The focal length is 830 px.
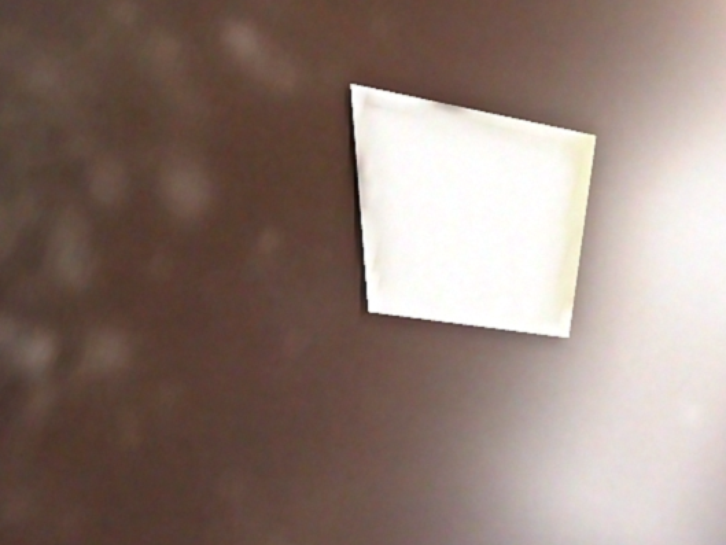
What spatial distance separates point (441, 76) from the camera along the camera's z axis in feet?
0.776

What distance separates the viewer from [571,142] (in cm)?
23.5

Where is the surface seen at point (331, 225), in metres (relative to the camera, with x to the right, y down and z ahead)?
(-0.009, -0.013, 0.237)

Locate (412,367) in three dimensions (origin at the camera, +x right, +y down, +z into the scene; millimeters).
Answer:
(14, 27, 239)

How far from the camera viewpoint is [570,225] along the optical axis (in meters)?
0.235

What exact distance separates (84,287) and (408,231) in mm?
93

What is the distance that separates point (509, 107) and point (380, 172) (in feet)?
0.137

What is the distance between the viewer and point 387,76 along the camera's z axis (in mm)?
236

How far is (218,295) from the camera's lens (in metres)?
0.237

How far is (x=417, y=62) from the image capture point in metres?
0.236

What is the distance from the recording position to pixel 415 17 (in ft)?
0.773

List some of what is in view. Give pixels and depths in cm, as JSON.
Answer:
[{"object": "square paper scrap", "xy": [485, 210], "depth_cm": 23.5}]

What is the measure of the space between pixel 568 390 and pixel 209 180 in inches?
4.69

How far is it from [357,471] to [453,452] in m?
0.028

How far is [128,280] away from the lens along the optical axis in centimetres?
23.6
